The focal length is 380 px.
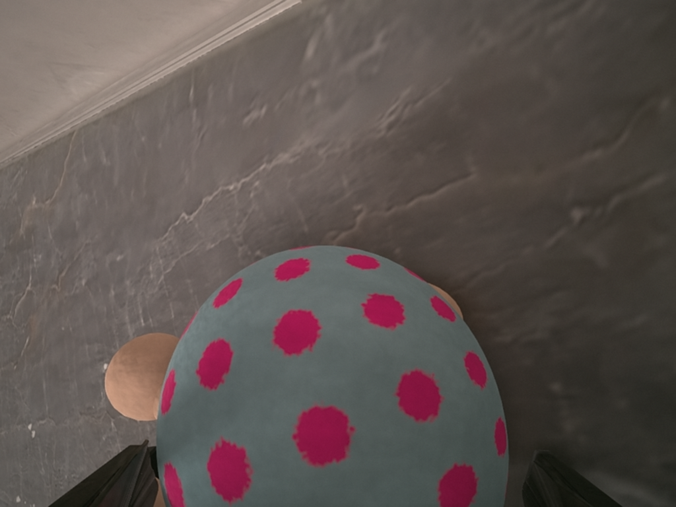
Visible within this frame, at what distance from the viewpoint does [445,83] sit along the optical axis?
13.0 cm

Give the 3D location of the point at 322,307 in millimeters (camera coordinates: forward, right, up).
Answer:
(78, -3, -11)

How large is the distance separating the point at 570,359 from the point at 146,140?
0.233 m

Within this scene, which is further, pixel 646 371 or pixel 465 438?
pixel 646 371

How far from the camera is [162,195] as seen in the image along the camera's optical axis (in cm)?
21.2

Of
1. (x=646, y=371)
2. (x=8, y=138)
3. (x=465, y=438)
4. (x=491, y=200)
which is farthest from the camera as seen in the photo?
(x=8, y=138)

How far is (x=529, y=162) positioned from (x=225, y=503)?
0.377 feet

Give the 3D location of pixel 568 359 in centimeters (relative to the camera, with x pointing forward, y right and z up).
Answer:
(10.5, 6.3, -2.9)

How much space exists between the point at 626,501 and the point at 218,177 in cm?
18.8

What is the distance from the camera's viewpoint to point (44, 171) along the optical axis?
297 millimetres

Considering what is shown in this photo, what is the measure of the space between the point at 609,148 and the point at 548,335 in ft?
0.175

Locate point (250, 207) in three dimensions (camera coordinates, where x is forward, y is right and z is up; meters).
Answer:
(0.175, -0.040, 0.021)

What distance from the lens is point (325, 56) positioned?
159 millimetres

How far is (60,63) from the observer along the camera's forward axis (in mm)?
260

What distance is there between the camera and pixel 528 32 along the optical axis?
11.7 cm

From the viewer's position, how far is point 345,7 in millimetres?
155

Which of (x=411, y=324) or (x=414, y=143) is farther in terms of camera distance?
(x=414, y=143)

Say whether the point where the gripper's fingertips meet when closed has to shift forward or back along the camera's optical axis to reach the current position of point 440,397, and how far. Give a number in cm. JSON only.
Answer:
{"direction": "back", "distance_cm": 2.3}

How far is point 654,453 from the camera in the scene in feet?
0.309

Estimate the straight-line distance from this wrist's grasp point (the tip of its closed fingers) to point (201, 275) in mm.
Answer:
125

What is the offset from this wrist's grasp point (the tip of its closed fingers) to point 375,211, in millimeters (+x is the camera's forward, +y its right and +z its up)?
(47, 14, 68)

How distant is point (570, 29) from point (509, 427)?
0.383 feet

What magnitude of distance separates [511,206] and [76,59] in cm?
29.0

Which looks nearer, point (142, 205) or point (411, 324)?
point (411, 324)

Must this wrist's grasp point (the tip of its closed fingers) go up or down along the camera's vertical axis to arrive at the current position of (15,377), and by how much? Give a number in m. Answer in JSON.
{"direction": "down", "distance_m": 0.043}

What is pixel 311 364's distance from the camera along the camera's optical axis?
0.071 m

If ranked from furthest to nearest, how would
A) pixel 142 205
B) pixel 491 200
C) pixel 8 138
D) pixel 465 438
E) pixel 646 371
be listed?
pixel 8 138 → pixel 142 205 → pixel 491 200 → pixel 646 371 → pixel 465 438
